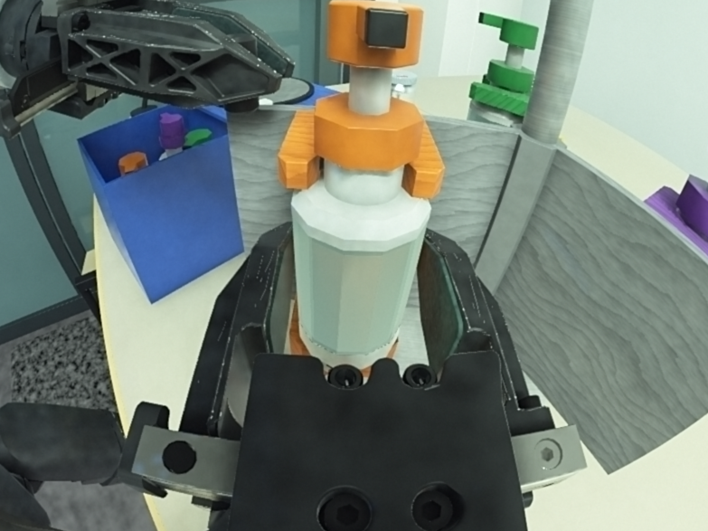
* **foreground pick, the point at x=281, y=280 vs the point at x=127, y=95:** The point at x=281, y=280.
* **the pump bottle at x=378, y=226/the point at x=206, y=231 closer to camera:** The pump bottle at x=378, y=226.
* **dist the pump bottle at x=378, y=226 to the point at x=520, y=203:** 8 cm.
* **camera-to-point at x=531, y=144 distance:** 12 cm.
